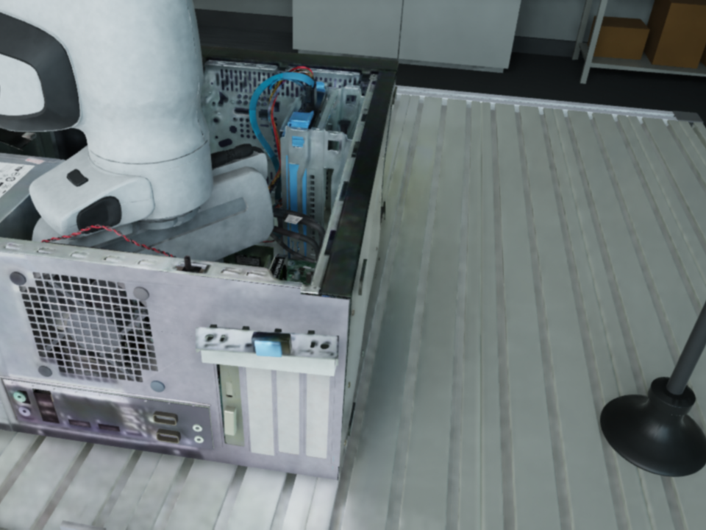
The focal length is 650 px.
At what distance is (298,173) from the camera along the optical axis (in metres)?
0.644

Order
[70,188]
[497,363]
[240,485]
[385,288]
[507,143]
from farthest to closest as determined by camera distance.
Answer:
[507,143]
[385,288]
[497,363]
[240,485]
[70,188]

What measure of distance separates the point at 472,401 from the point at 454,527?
115 millimetres

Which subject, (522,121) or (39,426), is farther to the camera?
(522,121)

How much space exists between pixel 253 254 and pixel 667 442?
392 mm

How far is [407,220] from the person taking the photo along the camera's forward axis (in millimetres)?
793

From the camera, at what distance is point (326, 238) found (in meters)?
0.440

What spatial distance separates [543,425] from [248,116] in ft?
1.527

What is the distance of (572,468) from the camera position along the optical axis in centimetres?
50.8

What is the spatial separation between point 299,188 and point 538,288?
28.1 centimetres

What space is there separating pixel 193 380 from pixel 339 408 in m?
0.102

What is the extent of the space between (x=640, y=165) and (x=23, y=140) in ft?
2.616

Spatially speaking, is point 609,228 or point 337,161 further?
point 609,228

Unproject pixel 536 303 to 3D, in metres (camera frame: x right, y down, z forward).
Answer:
(0.192, 0.041, 0.694)

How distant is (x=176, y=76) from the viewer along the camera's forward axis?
1.403ft

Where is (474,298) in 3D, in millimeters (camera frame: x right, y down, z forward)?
(125, 34, 675)

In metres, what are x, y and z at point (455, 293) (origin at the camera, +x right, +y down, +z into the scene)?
(0.106, 0.029, 0.680)

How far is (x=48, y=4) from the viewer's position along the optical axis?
0.403 metres

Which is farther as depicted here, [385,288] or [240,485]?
[385,288]

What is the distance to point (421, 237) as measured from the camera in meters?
0.764

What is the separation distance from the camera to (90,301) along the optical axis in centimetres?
41.6

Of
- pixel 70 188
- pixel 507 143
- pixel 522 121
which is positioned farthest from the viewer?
pixel 522 121

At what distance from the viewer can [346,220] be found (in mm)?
454
